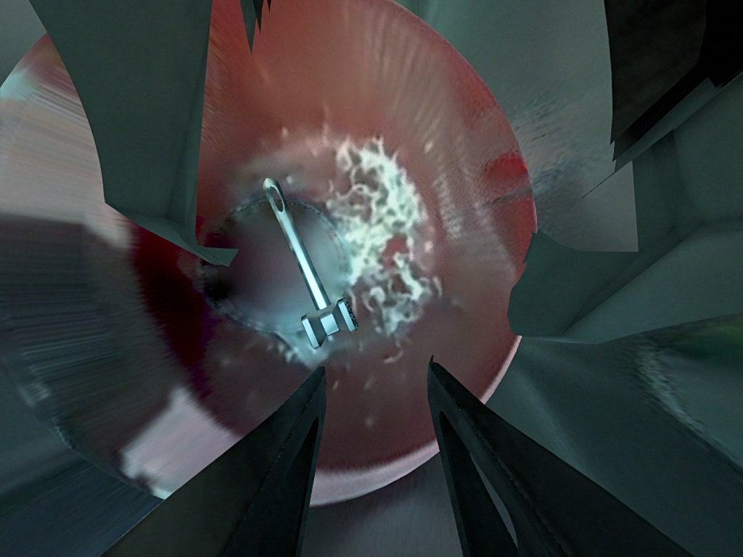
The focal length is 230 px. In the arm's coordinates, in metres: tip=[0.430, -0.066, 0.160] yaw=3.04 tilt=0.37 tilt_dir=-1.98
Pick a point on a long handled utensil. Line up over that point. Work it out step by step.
Long handled utensil: pixel (315, 283)
Going straight down, the gripper lands at: (355, 300)
Offset right in the picture ≈ -0.053 m
Offset up in the picture ≈ 0.027 m
Picture right, in the arm's axes = (cos(yaw), sin(yaw)) = (cos(3.04), sin(3.04)) = (-0.995, 0.101)
Picture up, in the arm's axes = (-sin(yaw), cos(yaw)) = (-0.101, -0.995)
Move = offset right × picture right + offset up × picture up = -0.053 × (-0.995, 0.101) + 0.027 × (-0.101, -0.995) = (0.050, -0.032) m
Target = tip + move = (0.430, -0.066) + (0.050, -0.032) = (0.480, -0.098) m
Length of the move = √(0.050² + (-0.032)²) = 0.059 m
Lined up before the move (within 0.02 m)? 0.059 ≥ 0.02, so no
